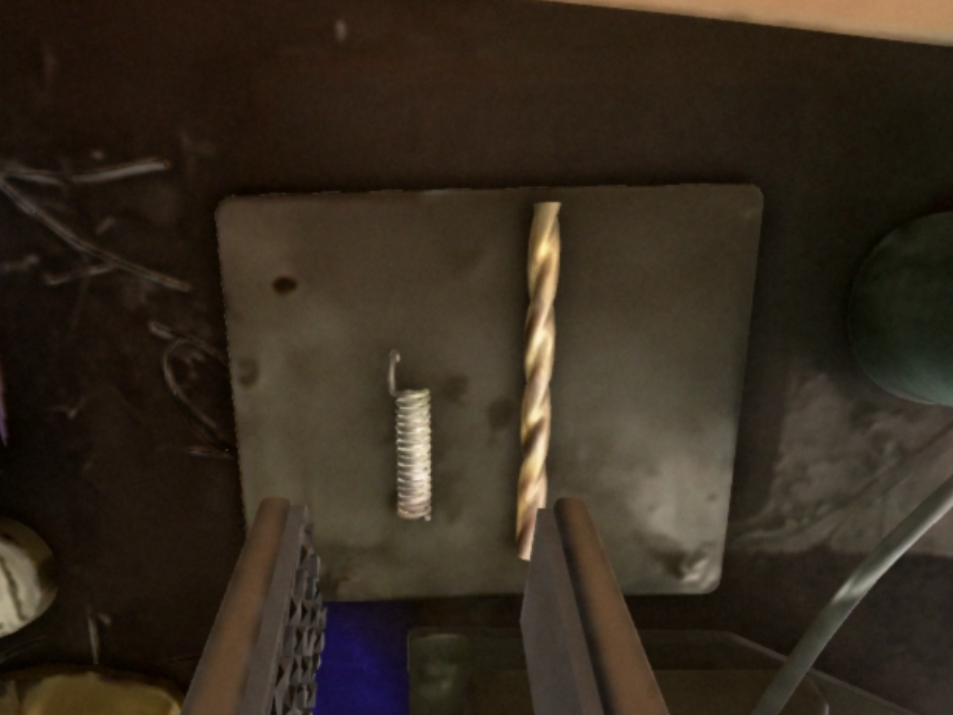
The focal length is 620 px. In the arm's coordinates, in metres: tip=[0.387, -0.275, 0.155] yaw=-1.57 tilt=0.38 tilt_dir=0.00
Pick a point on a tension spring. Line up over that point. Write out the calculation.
Tension spring: at (406, 443)
Going straight down, the gripper lands at: (421, 390)
Offset right in the image ≈ -0.005 m
Offset up in the image ≈ -0.019 m
Image right, in the arm's axes = (cos(yaw), sin(yaw)) = (cos(-1.57), sin(-1.57)) = (0.001, -1.000)
Image up, in the arm's axes = (-sin(yaw), cos(yaw)) = (1.000, 0.001)
Move = offset right × image right + offset up × image up = -0.005 × (0.001, -1.000) + (-0.019) × (1.000, 0.001) = (-0.019, 0.005) m
Goal = tip + move = (0.387, -0.275) + (-0.019, 0.005) = (0.368, -0.270) m
Length of the move = √((-0.019)² + 0.005²) = 0.01965 m
Lined up before moving (within 0.02 m)? 0.01965 < 0.02, so yes
